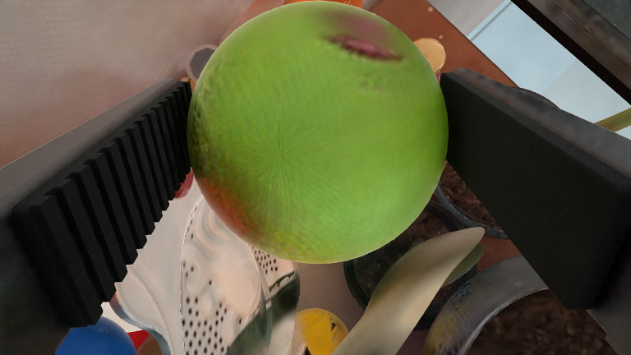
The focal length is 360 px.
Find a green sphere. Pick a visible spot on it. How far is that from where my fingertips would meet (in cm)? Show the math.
Where the fingertips would meet: at (316, 103), depth ≈ 10.9 cm
Green sphere: at (338, 103), depth ≈ 6.8 cm
Forward = object depth − fingertip depth = 6.8 − 10.9 = -4.1 cm
Right of the fingertips ≈ 0.4 cm
Down from the fingertips ≈ 0.8 cm
Distance = √(forward² + right² + down²) = √((-4.1)² + 0.4² + 0.8²) = 4.2 cm
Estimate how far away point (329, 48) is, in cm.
7.0
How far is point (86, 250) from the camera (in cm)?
5.0
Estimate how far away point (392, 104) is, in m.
0.071
